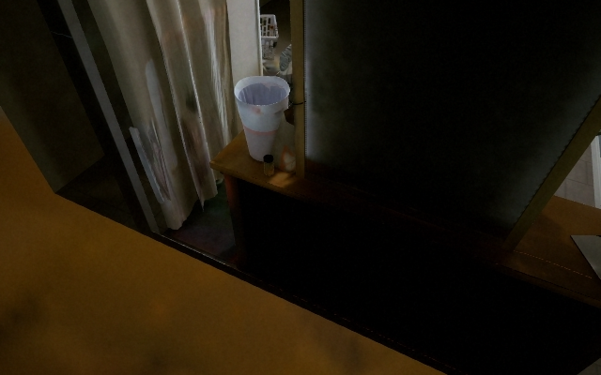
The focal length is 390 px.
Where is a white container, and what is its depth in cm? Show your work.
Pixel: (263, 115)
Endpoints: (237, 105), (288, 105)
Size in the image = 288 - 237 = 51 px
Real size: about 20.9 cm
Distance from the camera = focal length * real size / size in the image = 390 * 20.9 / 51 = 159.8 cm
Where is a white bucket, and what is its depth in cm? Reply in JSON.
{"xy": [258, 144], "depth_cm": 172.4}
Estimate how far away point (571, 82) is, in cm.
98.1
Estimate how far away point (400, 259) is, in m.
1.663
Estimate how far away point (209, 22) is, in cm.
215.4
